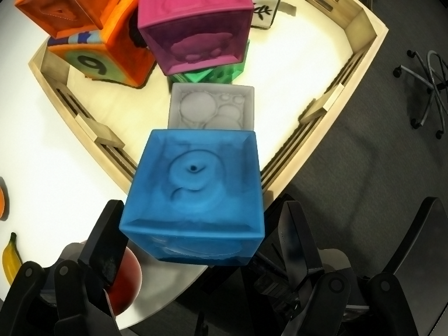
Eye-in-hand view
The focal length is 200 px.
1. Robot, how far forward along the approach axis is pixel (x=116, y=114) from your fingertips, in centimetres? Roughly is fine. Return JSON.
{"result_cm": 10}
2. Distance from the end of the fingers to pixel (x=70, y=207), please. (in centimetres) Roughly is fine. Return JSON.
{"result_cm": 18}
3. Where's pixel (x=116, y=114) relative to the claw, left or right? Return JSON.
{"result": "left"}
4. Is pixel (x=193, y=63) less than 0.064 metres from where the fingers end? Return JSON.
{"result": false}
